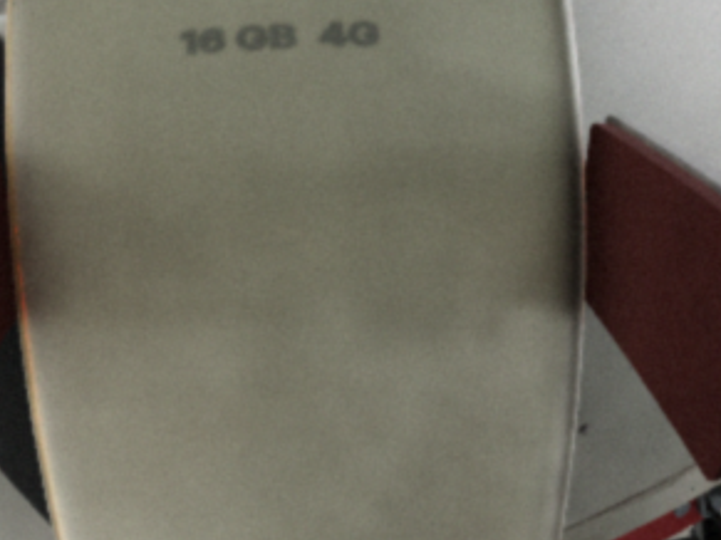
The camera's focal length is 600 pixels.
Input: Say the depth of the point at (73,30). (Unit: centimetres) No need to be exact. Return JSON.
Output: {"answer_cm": 7}
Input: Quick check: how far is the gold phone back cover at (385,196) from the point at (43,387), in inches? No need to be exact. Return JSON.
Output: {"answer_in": 2}
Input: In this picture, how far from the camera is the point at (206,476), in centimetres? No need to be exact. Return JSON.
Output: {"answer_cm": 8}
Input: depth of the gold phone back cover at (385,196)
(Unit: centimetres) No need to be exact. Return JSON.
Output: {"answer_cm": 7}
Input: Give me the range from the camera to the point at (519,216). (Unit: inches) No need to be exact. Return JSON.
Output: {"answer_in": 3}
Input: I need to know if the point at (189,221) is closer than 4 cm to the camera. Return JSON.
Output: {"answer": false}
